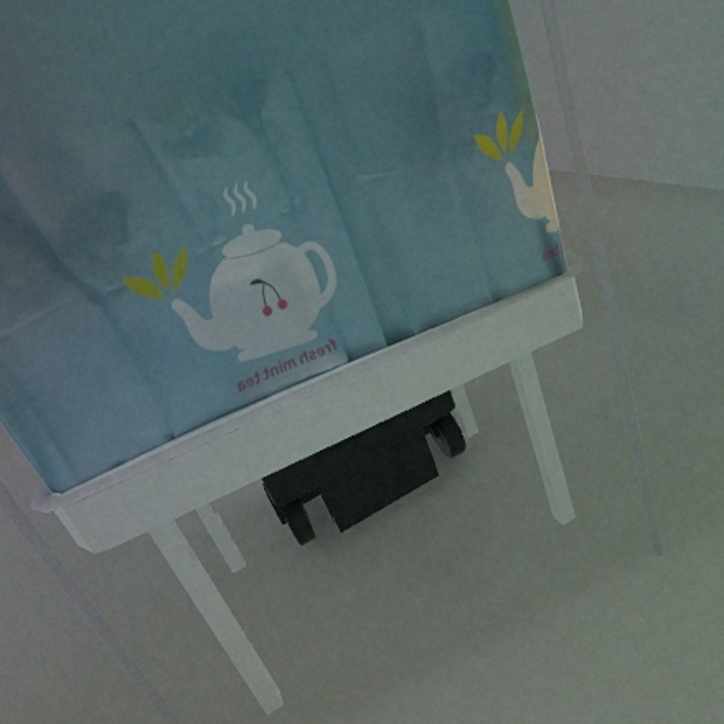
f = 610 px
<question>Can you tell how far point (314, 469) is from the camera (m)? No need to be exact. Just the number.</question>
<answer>1.7</answer>
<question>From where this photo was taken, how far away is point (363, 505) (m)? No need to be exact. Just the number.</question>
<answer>1.8</answer>
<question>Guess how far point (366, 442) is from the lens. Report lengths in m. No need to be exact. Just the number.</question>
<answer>1.7</answer>
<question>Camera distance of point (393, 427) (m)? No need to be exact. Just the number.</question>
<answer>1.7</answer>
